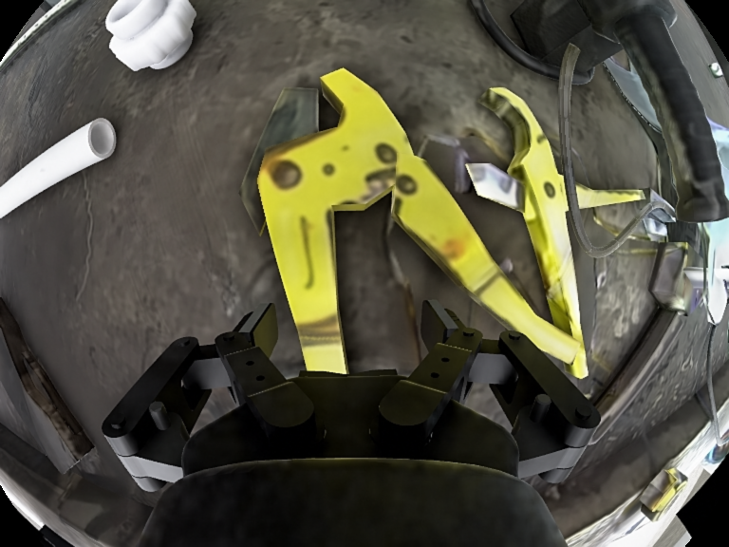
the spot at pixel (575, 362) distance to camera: 159 millimeters.
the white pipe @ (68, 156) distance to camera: 120 millimeters.
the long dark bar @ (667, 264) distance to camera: 161 millimeters.
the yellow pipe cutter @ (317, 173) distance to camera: 138 millimeters.
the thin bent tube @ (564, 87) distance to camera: 86 millimeters.
